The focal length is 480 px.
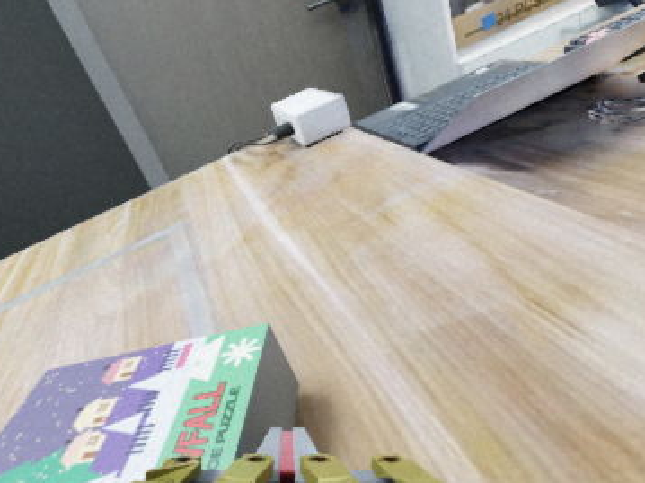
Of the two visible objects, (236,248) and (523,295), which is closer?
(523,295)

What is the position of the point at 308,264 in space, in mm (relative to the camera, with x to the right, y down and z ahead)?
(-15, 21, 393)

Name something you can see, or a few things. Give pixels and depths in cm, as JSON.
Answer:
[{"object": "black laptop", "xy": [415, 126], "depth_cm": 70.3}, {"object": "white power strip", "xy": [326, 108], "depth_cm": 65.5}]

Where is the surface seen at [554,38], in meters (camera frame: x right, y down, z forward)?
(0.767, -0.672, 1.749)

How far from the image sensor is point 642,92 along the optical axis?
1.955ft

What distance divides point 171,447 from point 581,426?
6.75 inches

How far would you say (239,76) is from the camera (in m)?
1.869

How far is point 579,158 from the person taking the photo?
0.511 metres

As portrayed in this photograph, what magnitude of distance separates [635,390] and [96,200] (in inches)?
74.97

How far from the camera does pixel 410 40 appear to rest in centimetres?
186.8

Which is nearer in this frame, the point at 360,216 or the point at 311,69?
the point at 360,216

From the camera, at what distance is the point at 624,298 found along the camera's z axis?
0.257 m

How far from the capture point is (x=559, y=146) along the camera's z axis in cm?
54.8

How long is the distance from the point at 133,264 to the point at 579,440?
455mm

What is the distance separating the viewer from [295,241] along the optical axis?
43.7cm

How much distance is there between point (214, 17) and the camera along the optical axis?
1772 millimetres

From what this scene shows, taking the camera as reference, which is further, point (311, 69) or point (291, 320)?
point (311, 69)

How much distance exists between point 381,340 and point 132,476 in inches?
6.21
